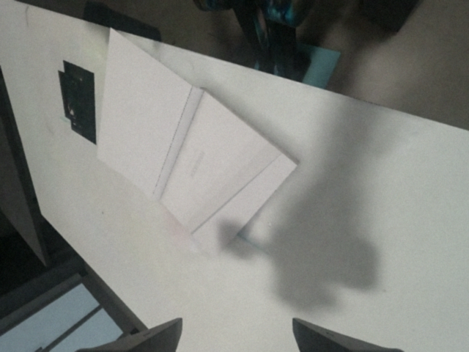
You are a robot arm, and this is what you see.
10 centimeters wide hole, the white book seen at (199,187) pass or not
Write 1 for yes and 0 for no.
=> 0
